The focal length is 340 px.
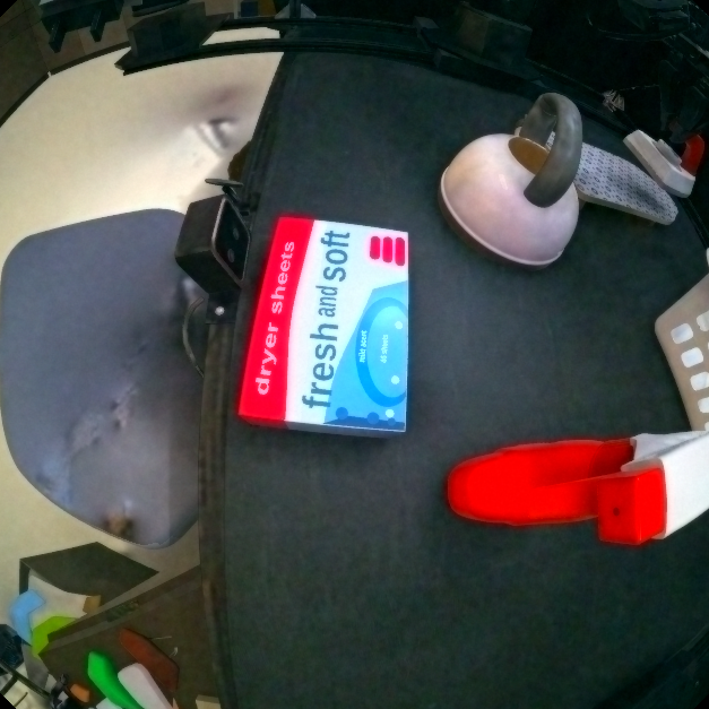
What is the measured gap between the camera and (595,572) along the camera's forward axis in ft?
0.554

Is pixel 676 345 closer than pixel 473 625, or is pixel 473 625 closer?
pixel 473 625

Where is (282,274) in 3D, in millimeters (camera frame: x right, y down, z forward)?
(-40, -44, 179)

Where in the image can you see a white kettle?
(486, 184)

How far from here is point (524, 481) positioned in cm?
13.0

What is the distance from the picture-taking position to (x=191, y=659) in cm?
20.0

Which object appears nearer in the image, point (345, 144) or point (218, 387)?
point (218, 387)

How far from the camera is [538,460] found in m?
0.129

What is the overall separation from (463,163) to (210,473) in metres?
0.272

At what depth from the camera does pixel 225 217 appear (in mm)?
177

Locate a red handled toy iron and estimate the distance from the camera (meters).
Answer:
(671, 178), 0.202 meters

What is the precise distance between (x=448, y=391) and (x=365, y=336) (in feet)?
0.228

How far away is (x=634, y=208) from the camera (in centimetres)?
26.2

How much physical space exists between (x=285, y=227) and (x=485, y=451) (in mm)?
183

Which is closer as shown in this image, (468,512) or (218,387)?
(468,512)

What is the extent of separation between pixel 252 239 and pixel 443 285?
14.0 centimetres

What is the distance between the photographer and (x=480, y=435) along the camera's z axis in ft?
0.644

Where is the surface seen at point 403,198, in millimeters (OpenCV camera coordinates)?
(40, -128, 255)

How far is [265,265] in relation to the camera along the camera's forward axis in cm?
21.9
